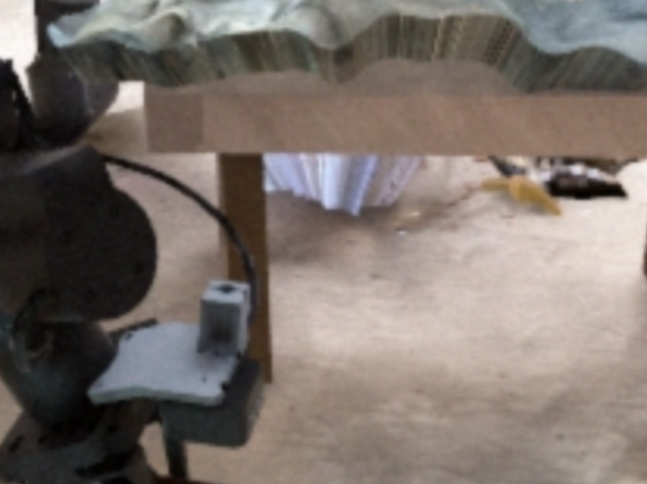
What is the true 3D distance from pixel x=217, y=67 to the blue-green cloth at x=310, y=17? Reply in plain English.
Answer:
Roughly 2.7 inches in a straight line.
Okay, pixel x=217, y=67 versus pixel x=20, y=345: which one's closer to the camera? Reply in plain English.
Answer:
Pixel x=20, y=345, I think.
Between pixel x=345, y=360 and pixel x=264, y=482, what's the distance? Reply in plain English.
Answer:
Straight line: 5.5 inches.
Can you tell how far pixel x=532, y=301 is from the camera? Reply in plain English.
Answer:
Around 34.3 inches.
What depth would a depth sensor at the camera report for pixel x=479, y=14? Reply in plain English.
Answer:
Estimated at 24.2 inches.
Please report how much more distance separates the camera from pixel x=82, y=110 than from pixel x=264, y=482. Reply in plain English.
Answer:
Around 17.1 inches deeper.
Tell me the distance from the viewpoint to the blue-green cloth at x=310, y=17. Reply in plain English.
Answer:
Approximately 24.7 inches.
